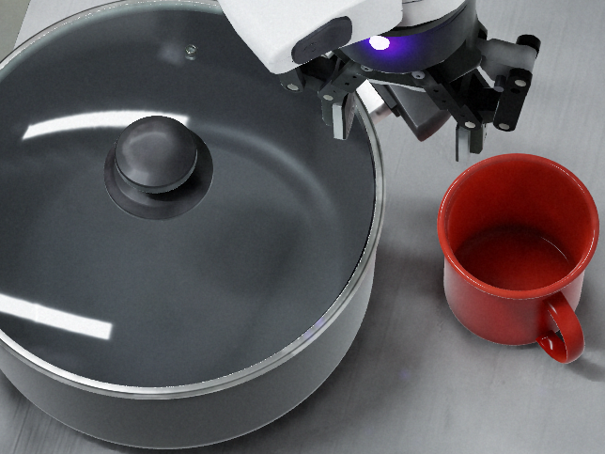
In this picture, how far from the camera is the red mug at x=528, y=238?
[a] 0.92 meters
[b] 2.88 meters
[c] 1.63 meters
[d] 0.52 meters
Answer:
[c]
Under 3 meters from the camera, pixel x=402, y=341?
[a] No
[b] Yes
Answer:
[b]
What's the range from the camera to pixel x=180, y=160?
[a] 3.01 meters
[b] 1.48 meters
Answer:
[b]
